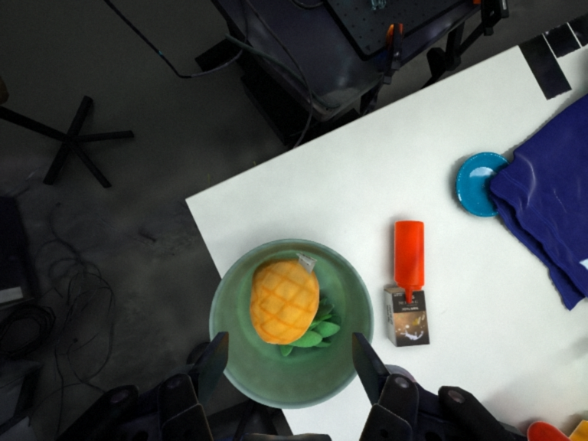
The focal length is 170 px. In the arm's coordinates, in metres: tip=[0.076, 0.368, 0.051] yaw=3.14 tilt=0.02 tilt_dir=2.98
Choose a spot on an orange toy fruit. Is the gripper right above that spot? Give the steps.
Orange toy fruit: at (277, 321)
Going straight down, the gripper lands at: (290, 310)
Offset right in the picture ≈ -0.013 m
Offset up in the picture ≈ -0.010 m
Picture right, in the arm's axes = (cos(yaw), sin(yaw)) = (cos(3.14), sin(3.14)) = (-1.000, 0.002)
Picture up, in the arm's axes = (-sin(yaw), cos(yaw)) = (-0.002, -1.000)
Move = offset right × picture right + offset up × picture up = -0.013 × (-1.000, 0.002) + (-0.010) × (-0.002, -1.000) = (0.013, 0.010) m
Goal = tip + move = (0.076, 0.368) + (0.013, 0.010) = (0.089, 0.378) m
Distance to move = √(0.013² + 0.010²) = 0.016 m
Lined up (within 0.02 m)? 0.016 < 0.02, so yes
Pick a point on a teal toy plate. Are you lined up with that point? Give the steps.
Teal toy plate: at (468, 184)
Going straight down, the gripper lands at: (290, 310)
Offset right in the picture ≈ 0.279 m
Offset up in the picture ≈ 0.149 m
Picture right, in the arm's axes = (cos(yaw), sin(yaw)) = (cos(3.14), sin(3.14)) = (-1.000, 0.002)
Picture up, in the arm's axes = (-sin(yaw), cos(yaw)) = (-0.002, -1.000)
Move = offset right × picture right + offset up × picture up = 0.279 × (-1.000, 0.002) + 0.149 × (-0.002, -1.000) = (-0.279, -0.148) m
Goal = tip + move = (0.076, 0.368) + (-0.279, -0.148) = (-0.203, 0.220) m
Distance to move = √((-0.279)² + (-0.148)²) = 0.316 m
Lined up (within 0.02 m)? 0.316 ≥ 0.02, so no
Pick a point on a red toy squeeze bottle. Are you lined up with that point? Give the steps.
Red toy squeeze bottle: at (409, 230)
Going straight down, the gripper lands at: (290, 310)
Offset right in the picture ≈ 0.164 m
Offset up in the picture ≈ 0.078 m
Picture right, in the arm's axes = (cos(yaw), sin(yaw)) = (cos(3.14), sin(3.14)) = (-1.000, 0.002)
Picture up, in the arm's axes = (-sin(yaw), cos(yaw)) = (-0.002, -1.000)
Move = offset right × picture right + offset up × picture up = 0.164 × (-1.000, 0.002) + 0.078 × (-0.002, -1.000) = (-0.164, -0.078) m
Goal = tip + move = (0.076, 0.368) + (-0.164, -0.078) = (-0.088, 0.290) m
Distance to move = √((-0.164)² + (-0.078)²) = 0.182 m
Lined up (within 0.02 m)? 0.182 ≥ 0.02, so no
